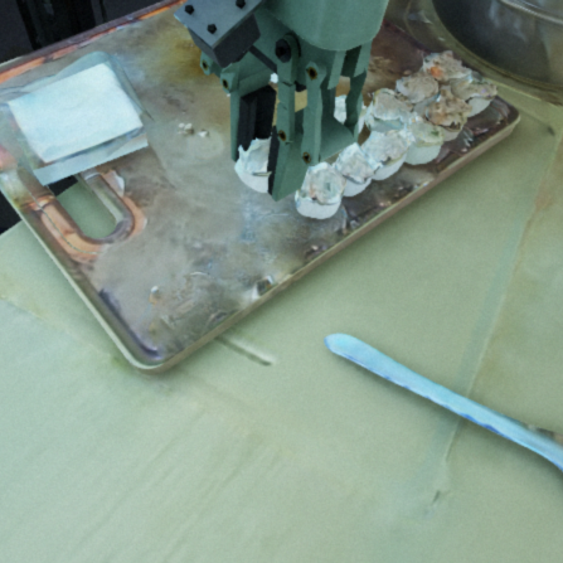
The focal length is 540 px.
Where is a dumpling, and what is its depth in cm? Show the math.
Location: (247, 161)
Edge pixels: (253, 141), (253, 188)
Size in the image = 188 - 141 = 47 px
Real size ≈ 3.0 cm
Depth = focal length * real size / size in the image = 540 * 3.0 / 47 = 34.5 cm
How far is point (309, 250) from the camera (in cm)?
36.4
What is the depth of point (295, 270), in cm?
35.5
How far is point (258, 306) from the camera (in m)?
0.353
